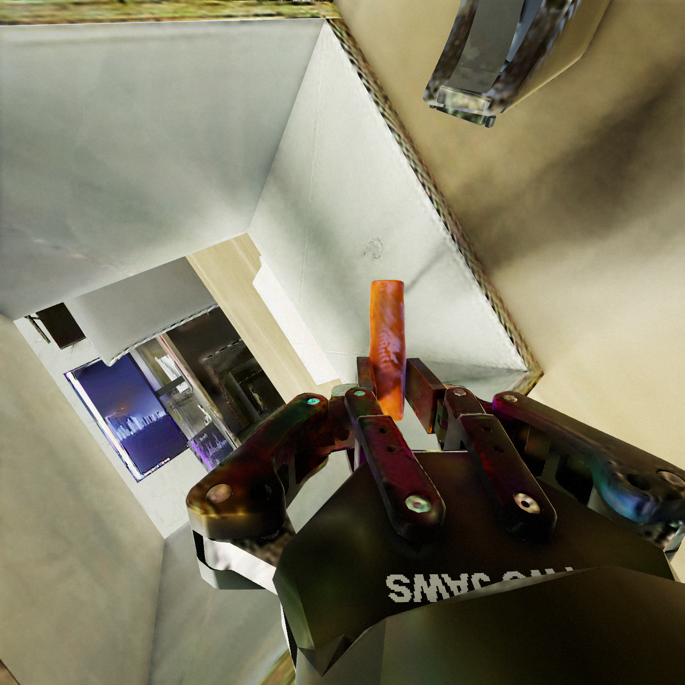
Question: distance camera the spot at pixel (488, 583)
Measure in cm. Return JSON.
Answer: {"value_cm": 6.3}

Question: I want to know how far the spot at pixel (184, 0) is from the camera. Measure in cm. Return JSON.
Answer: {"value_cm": 17.8}

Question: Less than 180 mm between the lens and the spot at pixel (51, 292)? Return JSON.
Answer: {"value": false}

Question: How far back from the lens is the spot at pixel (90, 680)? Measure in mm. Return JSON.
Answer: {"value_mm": 132}

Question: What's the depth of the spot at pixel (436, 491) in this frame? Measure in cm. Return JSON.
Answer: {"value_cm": 7.6}

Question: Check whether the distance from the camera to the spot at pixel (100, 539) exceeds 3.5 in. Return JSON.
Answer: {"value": true}

